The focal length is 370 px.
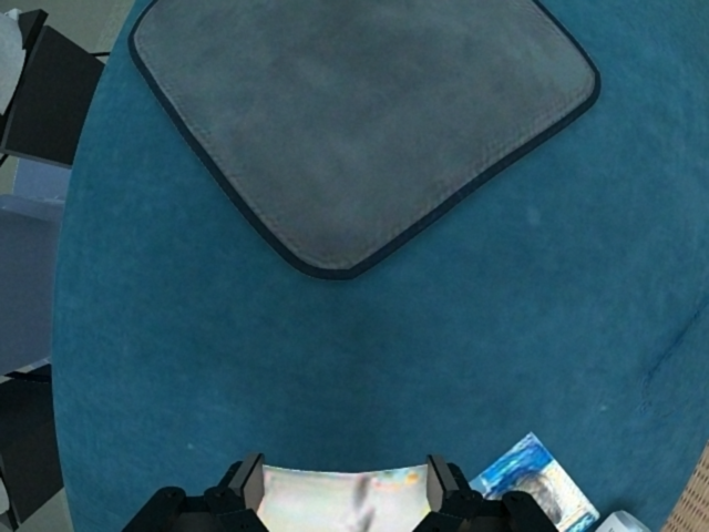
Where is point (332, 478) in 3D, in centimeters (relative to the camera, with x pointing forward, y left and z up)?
(15.2, 1.0, -9.9)

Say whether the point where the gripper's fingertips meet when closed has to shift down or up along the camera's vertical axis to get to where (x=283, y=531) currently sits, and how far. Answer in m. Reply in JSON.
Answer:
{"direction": "down", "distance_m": 0.026}

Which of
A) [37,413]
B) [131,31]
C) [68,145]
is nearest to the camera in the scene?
[131,31]

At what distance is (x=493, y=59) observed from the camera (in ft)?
0.748

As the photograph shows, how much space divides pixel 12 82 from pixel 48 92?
5.5cm

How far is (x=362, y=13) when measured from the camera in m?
0.226

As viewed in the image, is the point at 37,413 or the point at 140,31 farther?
the point at 37,413

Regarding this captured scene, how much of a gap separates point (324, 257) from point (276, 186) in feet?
0.186

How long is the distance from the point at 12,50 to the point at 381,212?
0.407m

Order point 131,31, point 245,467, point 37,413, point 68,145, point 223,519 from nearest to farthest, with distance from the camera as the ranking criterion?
point 223,519, point 245,467, point 131,31, point 68,145, point 37,413

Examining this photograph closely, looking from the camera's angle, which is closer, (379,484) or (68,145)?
(379,484)

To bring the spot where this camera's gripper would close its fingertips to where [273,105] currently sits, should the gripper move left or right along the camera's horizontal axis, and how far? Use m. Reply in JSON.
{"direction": "left", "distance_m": 0.051}

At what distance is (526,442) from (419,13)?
343 mm

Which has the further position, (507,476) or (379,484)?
(507,476)

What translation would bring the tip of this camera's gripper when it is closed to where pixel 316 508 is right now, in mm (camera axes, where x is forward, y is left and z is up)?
(-14, 13, -14)

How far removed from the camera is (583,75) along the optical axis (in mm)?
228

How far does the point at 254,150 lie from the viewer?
0.765 feet

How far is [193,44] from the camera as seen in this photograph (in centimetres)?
22.8

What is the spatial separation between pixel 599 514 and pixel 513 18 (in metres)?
0.469

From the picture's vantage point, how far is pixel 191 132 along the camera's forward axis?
232 millimetres

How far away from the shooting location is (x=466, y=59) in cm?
22.8

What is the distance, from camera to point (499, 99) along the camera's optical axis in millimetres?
230

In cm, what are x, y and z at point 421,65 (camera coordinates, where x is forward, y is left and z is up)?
(22.9, -4.7, 14.1)

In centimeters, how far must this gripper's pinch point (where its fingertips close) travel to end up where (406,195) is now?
16.8

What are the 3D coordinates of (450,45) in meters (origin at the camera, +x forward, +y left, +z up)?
(0.228, -0.070, 0.160)

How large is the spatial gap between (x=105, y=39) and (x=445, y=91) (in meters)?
1.327

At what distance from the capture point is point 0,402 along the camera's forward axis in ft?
1.107
